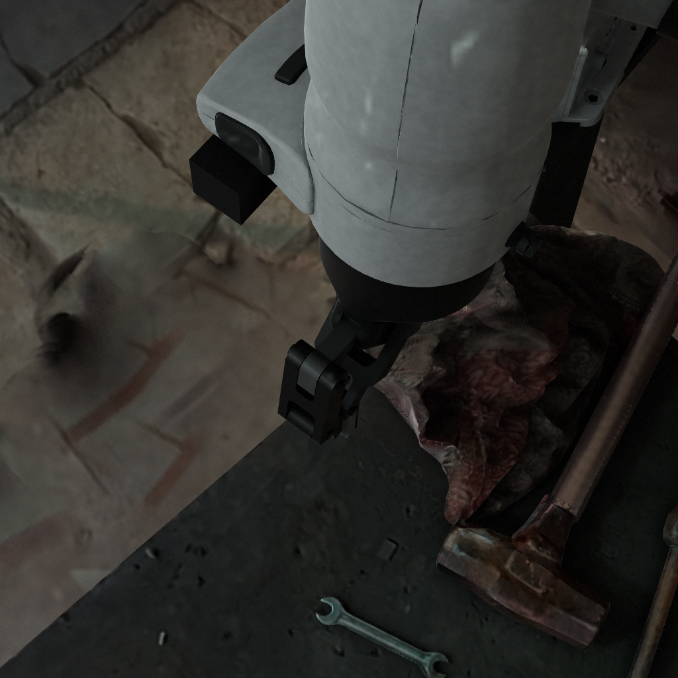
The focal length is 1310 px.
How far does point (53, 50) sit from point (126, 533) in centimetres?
87.6

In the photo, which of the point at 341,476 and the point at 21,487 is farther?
the point at 21,487

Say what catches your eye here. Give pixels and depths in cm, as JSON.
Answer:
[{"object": "hammer", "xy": [514, 564], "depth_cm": 90.9}, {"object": "spanner", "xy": [373, 635], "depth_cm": 93.2}, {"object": "long screwdriver", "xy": [662, 593], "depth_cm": 92.3}]

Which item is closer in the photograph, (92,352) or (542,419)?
(542,419)

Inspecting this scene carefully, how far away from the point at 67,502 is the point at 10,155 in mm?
621

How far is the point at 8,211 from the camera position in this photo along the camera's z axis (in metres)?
2.193

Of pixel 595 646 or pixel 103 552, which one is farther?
pixel 103 552

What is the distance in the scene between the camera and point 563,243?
104.3cm

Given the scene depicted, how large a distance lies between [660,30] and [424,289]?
0.425 ft

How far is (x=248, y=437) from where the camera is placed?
2.039m

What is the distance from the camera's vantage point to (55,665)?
93.5cm

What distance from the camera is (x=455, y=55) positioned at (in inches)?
14.39

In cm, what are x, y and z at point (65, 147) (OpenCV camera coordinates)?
(-46.5, -32.5, 223.2)

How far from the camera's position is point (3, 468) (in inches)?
80.01

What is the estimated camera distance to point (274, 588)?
0.951 meters

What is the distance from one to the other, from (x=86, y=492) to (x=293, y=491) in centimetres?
110.1

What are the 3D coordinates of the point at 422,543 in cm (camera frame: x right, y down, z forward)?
(6.1, 14.9, 96.1)

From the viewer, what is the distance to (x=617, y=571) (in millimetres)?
949
